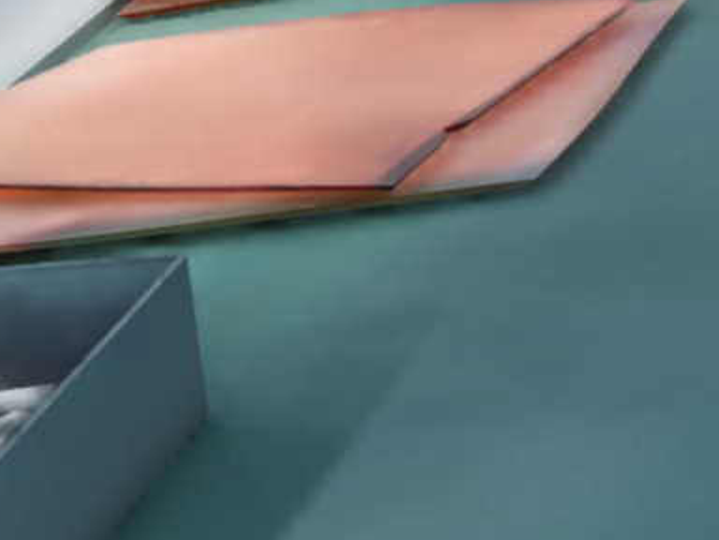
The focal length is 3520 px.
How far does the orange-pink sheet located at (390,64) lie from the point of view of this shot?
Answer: The estimated depth of the orange-pink sheet located at (390,64) from the camera is 1119 mm.
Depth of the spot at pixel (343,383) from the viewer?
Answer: From the look of it, the spot at pixel (343,383) is 877 mm from the camera.
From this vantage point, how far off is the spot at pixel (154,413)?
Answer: Relative to the camera, the spot at pixel (154,413) sits at a depth of 841 mm.
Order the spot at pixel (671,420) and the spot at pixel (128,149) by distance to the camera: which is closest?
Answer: The nearer to the camera, of the spot at pixel (671,420) and the spot at pixel (128,149), is the spot at pixel (671,420).
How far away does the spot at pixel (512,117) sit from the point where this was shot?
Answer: The spot at pixel (512,117) sits 1053 mm from the camera.
